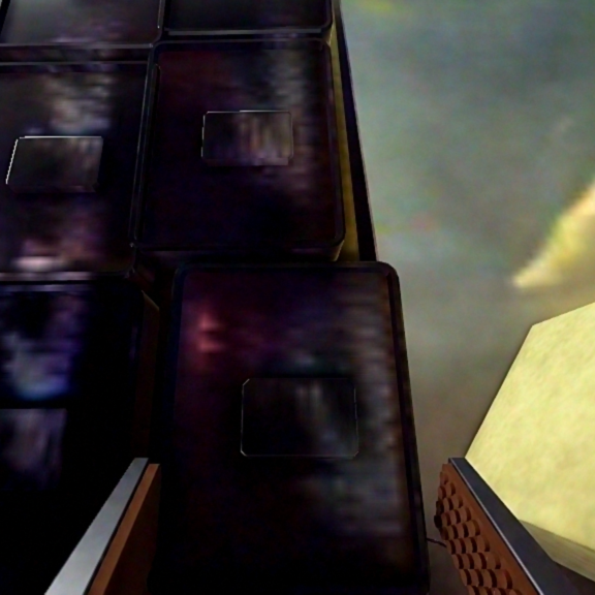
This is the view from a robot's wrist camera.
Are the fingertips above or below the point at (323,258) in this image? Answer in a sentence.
The fingertips appear below the point at (323,258) in the image.
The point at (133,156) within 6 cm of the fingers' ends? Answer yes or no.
No.
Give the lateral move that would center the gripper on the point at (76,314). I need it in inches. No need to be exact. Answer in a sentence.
The TCP must translate sideways to align with the point at (76,314), by 3 in to the left.
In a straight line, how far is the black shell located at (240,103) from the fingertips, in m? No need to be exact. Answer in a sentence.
The straight-line distance between the gripper tips and the black shell located at (240,103) is 0.13 m.
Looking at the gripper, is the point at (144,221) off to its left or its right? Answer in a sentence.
In this image, the point at (144,221) sits on the gripper's left.
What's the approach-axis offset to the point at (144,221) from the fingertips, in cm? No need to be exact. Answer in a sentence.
The remaining forward travel before the fingers are even with the point at (144,221) is 3 cm.
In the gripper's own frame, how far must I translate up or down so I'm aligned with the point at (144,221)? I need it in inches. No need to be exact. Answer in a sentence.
The up/down move of the end effector in its own frame that lines it up with the point at (144,221) is 3 in up.
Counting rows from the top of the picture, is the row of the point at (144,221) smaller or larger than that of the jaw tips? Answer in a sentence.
The row number is smaller for the point at (144,221).
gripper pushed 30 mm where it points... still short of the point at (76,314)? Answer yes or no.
No.
